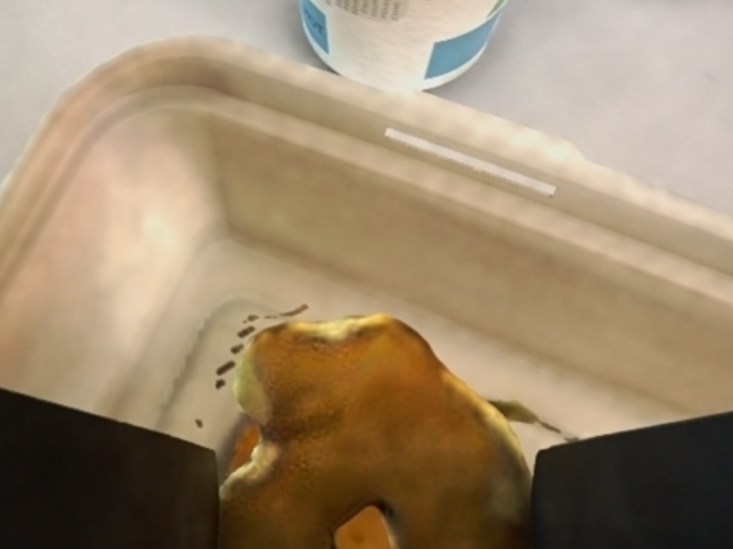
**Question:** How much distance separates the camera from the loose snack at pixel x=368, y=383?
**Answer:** 94 mm.

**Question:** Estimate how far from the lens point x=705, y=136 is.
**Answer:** 235 mm.

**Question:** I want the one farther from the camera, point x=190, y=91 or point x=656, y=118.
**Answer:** Point x=656, y=118.

